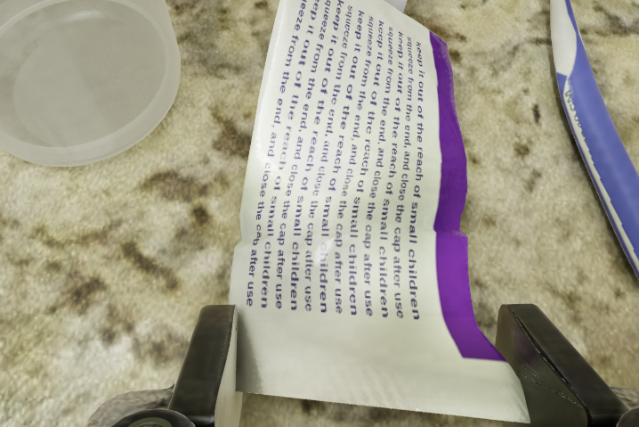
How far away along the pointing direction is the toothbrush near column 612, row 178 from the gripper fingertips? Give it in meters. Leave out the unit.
0.041

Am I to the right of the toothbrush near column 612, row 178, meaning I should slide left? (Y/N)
N

